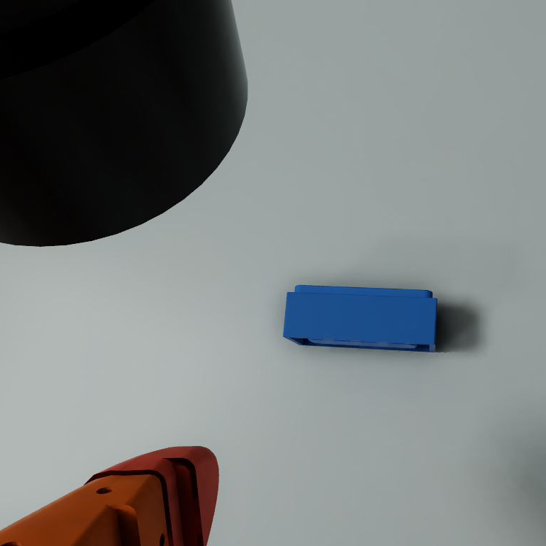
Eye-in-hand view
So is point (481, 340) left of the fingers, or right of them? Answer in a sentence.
To center on point (481, 340), the arm must translate right.

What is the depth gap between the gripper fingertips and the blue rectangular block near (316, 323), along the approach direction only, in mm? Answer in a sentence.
Along the gripper's pointing direction, the blue rectangular block near (316, 323) lies ahead of the fingertips by 55 mm.

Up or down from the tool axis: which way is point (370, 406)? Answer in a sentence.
In gripper coordinates, pointing straight at point (370, 406) requires the gripper to move down.

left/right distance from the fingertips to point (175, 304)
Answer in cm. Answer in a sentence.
The lateral offset of point (175, 304) from the gripper fingertips is 4.0 cm left.

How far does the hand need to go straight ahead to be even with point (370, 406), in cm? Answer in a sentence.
The along-axis distance from the fingertips to point (370, 406) works out to 6.2 cm.

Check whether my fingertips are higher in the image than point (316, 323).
Nope.

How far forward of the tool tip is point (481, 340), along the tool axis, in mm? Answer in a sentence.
Along the gripper's pointing direction, point (481, 340) lies ahead of the fingertips by 64 mm.

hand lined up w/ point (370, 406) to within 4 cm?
yep

